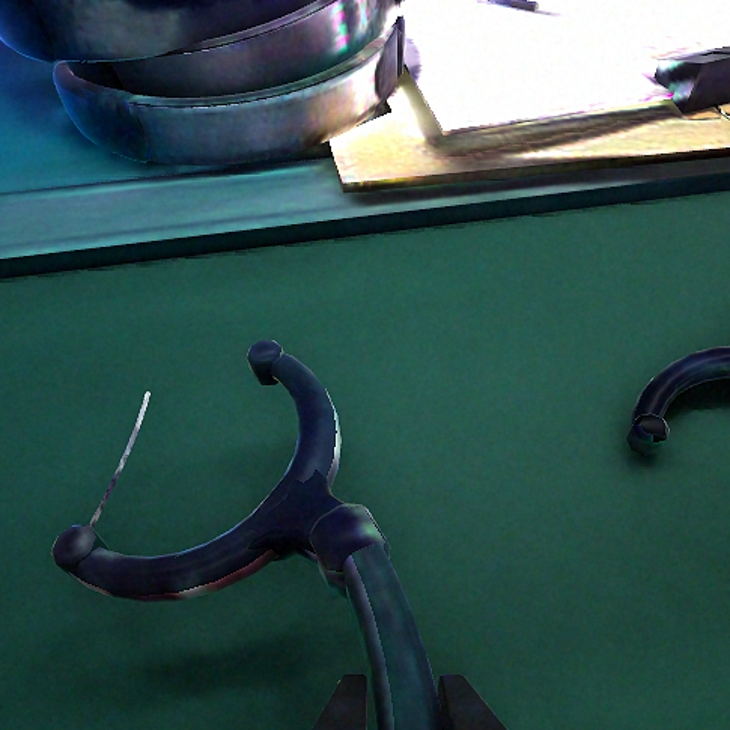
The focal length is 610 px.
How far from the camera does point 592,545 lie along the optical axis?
16.3 centimetres

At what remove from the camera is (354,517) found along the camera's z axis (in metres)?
0.122

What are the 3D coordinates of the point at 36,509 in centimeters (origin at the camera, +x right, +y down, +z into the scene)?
(-9.2, 4.1, 17.2)

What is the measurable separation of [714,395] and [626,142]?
5.17 inches

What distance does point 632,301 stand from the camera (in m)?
0.225

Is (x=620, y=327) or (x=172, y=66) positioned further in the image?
(x=172, y=66)

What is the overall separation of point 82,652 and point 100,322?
11.5cm

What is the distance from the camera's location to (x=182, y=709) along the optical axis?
13.8cm

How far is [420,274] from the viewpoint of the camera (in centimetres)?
23.5

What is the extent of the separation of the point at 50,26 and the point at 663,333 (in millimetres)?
263

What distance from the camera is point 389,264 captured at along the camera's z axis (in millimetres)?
240

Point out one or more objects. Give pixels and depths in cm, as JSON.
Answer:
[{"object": "small dark clip", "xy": [684, 74], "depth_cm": 27.6}]

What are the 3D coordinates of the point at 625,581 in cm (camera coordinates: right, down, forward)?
(6.7, 5.6, 15.7)

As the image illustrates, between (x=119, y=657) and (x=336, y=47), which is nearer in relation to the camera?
(x=119, y=657)

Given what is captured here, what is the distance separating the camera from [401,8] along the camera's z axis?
0.285 m

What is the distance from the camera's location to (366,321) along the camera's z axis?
0.719ft

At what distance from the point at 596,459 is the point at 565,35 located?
25.7 centimetres

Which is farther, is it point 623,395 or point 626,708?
point 623,395
